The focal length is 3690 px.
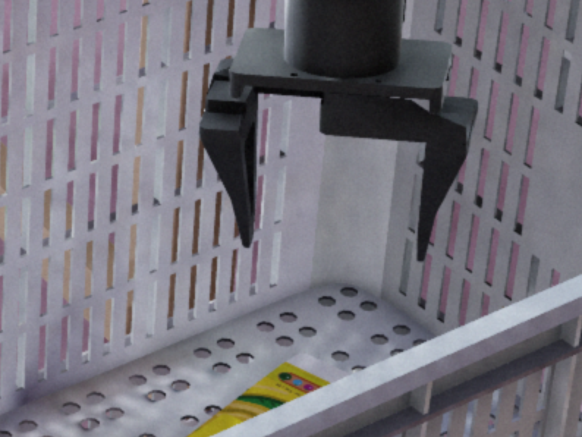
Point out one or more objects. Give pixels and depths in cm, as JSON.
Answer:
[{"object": "plastic crate", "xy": [356, 247], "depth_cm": 218.5}]

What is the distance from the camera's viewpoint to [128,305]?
7.563 feet

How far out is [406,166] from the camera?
7.009 feet

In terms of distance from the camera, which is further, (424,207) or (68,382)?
(68,382)

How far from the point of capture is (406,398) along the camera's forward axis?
64.20 inches

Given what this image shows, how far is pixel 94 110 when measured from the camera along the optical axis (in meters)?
2.947

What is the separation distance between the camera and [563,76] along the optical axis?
201.7 cm

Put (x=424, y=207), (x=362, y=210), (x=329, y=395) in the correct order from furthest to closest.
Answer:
(x=362, y=210), (x=424, y=207), (x=329, y=395)

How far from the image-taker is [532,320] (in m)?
1.645

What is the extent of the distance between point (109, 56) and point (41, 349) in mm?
704

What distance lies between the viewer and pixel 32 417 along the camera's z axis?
2.063 metres

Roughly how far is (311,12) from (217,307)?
43.0 centimetres

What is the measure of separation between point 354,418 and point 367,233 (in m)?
0.573

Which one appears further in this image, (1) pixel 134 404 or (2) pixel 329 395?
(1) pixel 134 404

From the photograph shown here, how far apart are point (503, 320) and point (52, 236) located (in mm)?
446

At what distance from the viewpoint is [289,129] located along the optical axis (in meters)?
2.115

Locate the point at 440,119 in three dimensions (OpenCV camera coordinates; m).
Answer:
(0.071, -0.047, 1.752)

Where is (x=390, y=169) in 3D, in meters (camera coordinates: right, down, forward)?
(0.058, -0.029, 2.148)
